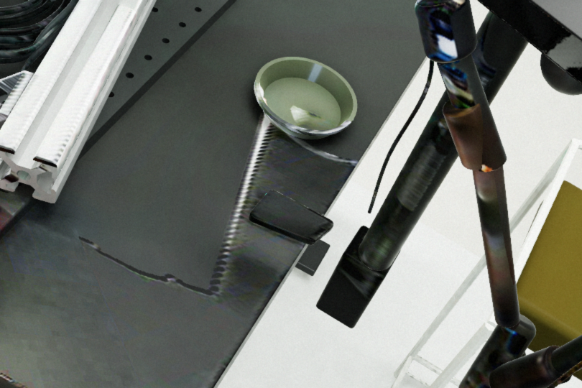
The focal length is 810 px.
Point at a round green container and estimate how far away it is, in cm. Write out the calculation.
Position in the image: (325, 109)
Edge pixels: (257, 74), (352, 122)
Size in the image = sqrt((352 - 257)^2 + (122 - 74)^2) = 106 px
Real size ≈ 8.2 cm
Distance = focal length * real size / size in the image = 810 * 8.2 / 106 = 62.7 cm
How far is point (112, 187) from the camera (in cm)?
54.1
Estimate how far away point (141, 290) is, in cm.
50.2
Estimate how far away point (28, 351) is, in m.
0.456
